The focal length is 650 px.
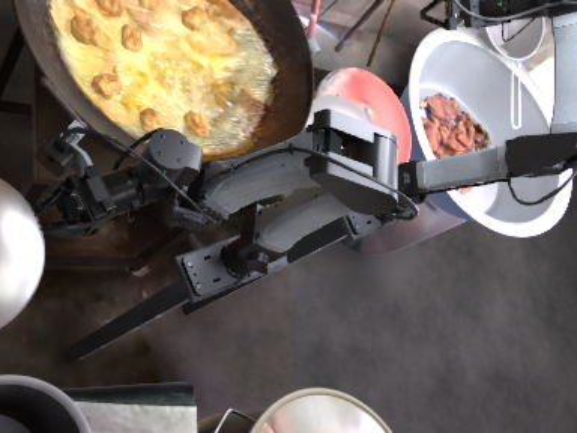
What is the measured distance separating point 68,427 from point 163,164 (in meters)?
0.428

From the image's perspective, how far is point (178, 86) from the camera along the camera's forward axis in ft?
4.397

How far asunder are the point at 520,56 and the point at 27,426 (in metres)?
1.995

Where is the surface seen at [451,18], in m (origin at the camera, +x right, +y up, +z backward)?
(0.275, 0.334, -1.106)

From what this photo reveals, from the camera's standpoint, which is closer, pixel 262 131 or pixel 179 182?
pixel 179 182

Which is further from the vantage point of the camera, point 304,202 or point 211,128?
point 211,128

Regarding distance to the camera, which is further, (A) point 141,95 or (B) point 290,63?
(B) point 290,63

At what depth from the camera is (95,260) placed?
1810 millimetres

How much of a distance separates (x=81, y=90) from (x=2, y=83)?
647mm

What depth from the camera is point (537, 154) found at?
1023 mm

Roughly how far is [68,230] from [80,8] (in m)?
0.625

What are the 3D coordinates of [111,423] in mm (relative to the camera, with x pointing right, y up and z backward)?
(-292, -342, -1060)

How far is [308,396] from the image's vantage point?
1.286 m

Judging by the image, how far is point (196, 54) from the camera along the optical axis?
1399 mm

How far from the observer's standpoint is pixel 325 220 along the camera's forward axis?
2.936 ft

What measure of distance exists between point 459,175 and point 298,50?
52.0 centimetres

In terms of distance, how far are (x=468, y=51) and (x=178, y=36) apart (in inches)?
49.07

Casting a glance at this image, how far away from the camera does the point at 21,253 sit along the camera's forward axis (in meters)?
0.745

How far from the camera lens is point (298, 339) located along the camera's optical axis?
225.5cm

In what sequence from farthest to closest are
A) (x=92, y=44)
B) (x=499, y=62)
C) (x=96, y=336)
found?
(x=499, y=62) > (x=96, y=336) > (x=92, y=44)

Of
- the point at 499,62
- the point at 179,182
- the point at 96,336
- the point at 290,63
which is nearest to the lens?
the point at 179,182

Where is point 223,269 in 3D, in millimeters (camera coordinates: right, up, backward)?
(-110, -89, -1082)

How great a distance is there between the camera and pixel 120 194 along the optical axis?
0.831 metres
